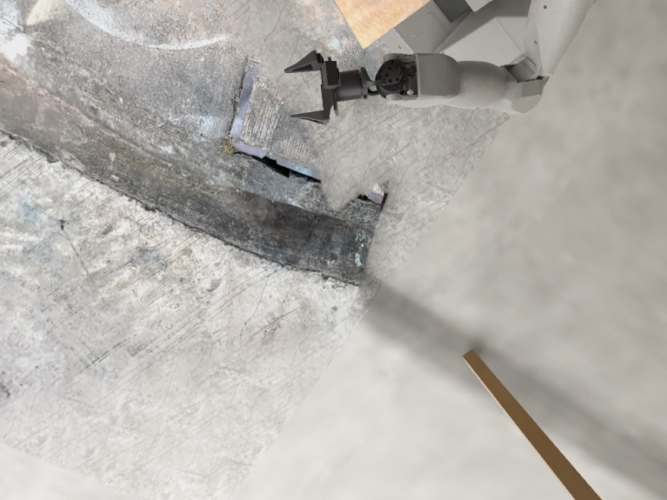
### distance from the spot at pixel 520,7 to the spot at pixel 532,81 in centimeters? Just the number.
54.1

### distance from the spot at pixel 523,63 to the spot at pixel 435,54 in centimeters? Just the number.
31.7

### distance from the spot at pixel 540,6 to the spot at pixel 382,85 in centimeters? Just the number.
36.8

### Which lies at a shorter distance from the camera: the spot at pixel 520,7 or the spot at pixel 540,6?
spot at pixel 540,6

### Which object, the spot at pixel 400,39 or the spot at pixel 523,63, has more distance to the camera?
spot at pixel 400,39

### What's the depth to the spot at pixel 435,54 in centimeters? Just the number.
76.8

